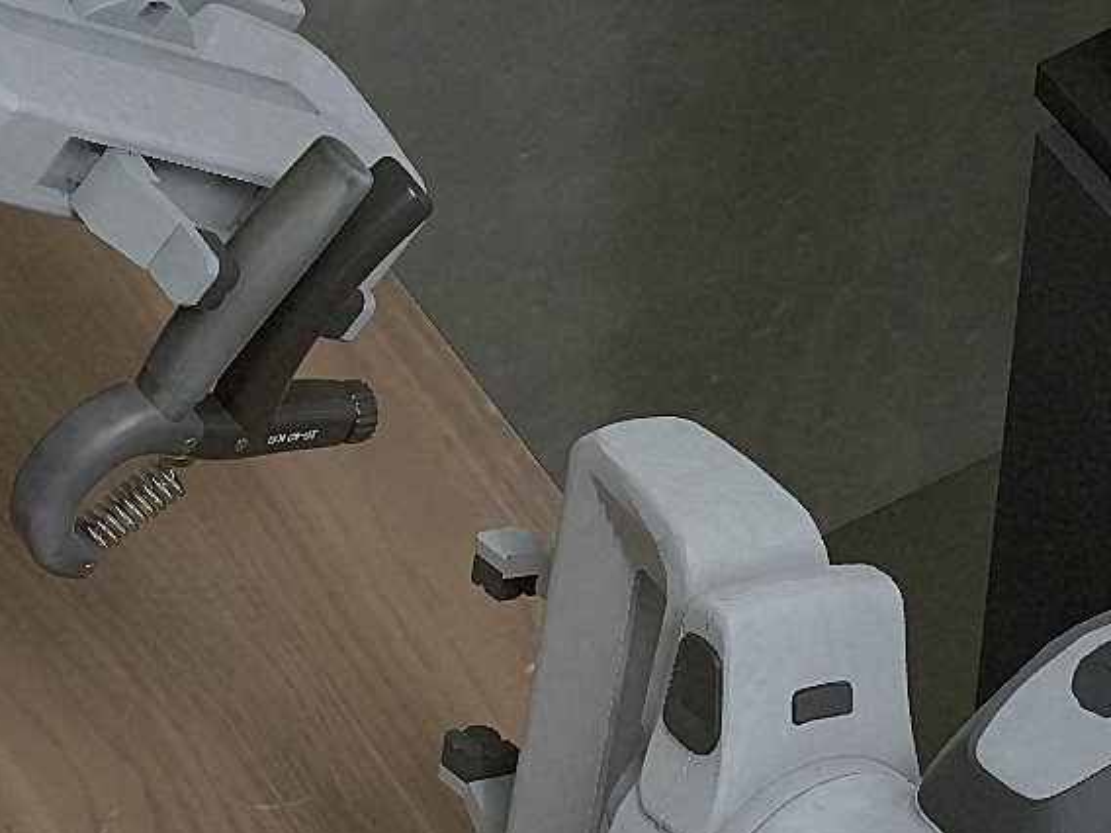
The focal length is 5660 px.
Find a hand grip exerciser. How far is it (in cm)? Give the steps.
Location: (161, 409)
Opposite edges: (76, 578), (428, 195)
Size in the image = sqrt((428 - 76)^2 + (578 - 195)^2) = 520 px
Physical size ≈ 15.6 cm
Depth = focal length * physical size / size in the image = 5660 * 15.6 / 520 = 169.8 cm
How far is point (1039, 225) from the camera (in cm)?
206.3
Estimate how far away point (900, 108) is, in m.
2.76
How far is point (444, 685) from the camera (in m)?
1.90
